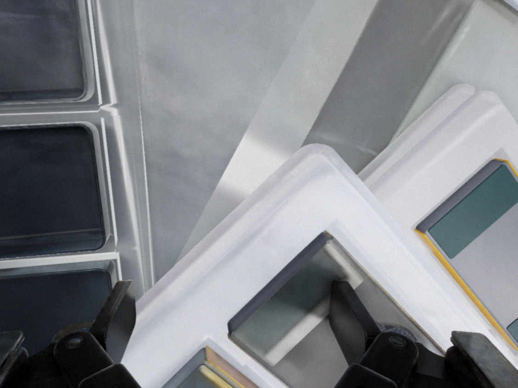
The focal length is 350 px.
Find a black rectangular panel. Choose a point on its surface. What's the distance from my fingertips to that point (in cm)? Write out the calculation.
Where the fingertips would meet: pixel (231, 283), depth ≈ 16.8 cm
Black rectangular panel: pixel (36, 198), depth ≈ 19.6 cm
Forward = object depth - fingertip depth = 19.6 - 16.8 = 2.8 cm
Right of the fingertips ≈ -10.8 cm
Down from the fingertips ≈ -3.9 cm
Distance = √(forward² + right² + down²) = √(2.8² + (-10.8)² + (-3.9)²) = 11.8 cm
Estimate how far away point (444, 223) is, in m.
0.204
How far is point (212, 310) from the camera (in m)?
0.152
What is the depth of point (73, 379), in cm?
9.4
